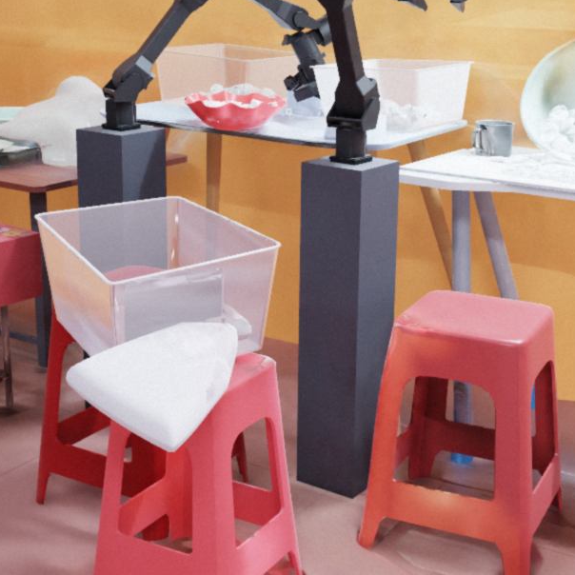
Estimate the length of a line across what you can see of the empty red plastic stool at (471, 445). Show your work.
Real span: about 44.6 cm
Edge pixels: (459, 534), (492, 297)
Span in pixels = sqrt((492 - 459)^2 + (534 - 297)^2) = 239 px
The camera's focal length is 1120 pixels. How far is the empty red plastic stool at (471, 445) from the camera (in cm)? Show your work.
Depth = focal length * real span / span in pixels = 1120 * 44.6 / 239 = 209.0 cm
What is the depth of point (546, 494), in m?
2.10
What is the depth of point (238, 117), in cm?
247.9
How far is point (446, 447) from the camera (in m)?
2.34
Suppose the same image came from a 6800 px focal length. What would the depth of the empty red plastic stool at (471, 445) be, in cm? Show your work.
Depth = focal length * real span / span in pixels = 6800 * 44.6 / 239 = 1269.0 cm
